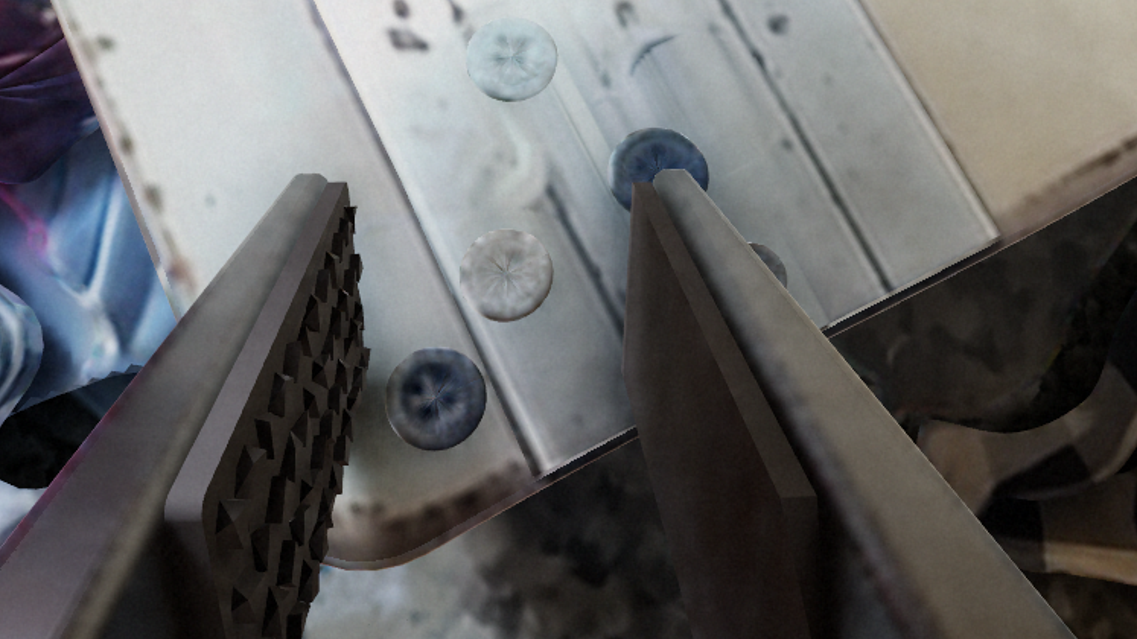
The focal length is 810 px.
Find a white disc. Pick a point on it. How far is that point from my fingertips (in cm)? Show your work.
Where the fingertips would meet: pixel (493, 280), depth ≈ 9.3 cm
White disc: pixel (518, 50), depth ≈ 10.3 cm
Forward = object depth - fingertip depth = 10.3 - 9.3 = 1.0 cm
Right of the fingertips ≈ 0.3 cm
Down from the fingertips ≈ -2.9 cm
Distance = √(forward² + right² + down²) = √(1.0² + 0.3² + (-2.9)²) = 3.1 cm
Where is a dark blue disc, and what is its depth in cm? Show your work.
Pixel: (448, 388)
Edge pixels: (436, 346), (436, 449)
Apparent size = 449 - 346 = 103 px
Actual size ≈ 1.2 cm
Distance from the camera = focal length × actual size / apparent size = 810 × 1.2 / 103 = 9.4 cm
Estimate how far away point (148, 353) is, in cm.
14.5
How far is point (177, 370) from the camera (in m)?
0.05
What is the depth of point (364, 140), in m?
0.10
